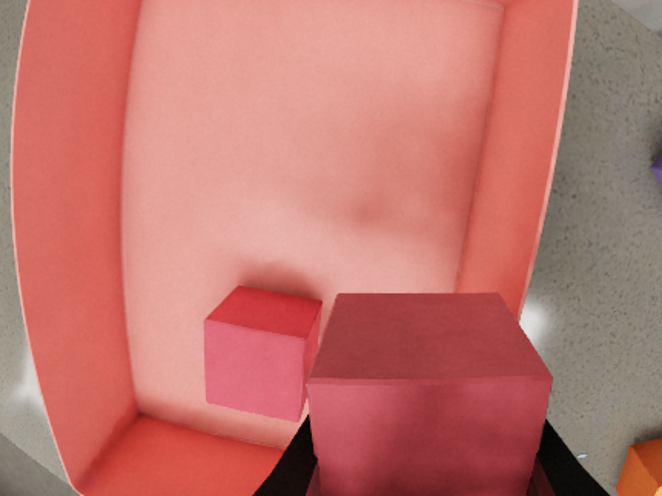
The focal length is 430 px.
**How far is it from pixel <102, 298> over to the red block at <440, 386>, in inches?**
9.9 inches.

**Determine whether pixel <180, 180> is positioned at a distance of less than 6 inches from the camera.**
Nope.

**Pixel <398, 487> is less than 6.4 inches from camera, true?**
Yep.

